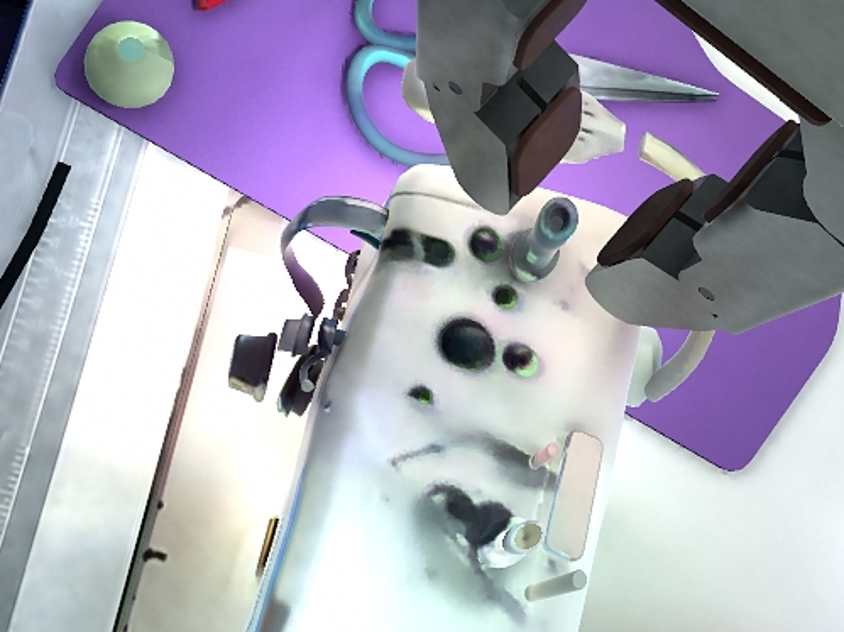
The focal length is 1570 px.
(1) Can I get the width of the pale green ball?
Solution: Approx. 41 mm.
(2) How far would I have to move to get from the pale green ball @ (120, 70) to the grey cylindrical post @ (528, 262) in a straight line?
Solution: Approx. 274 mm.
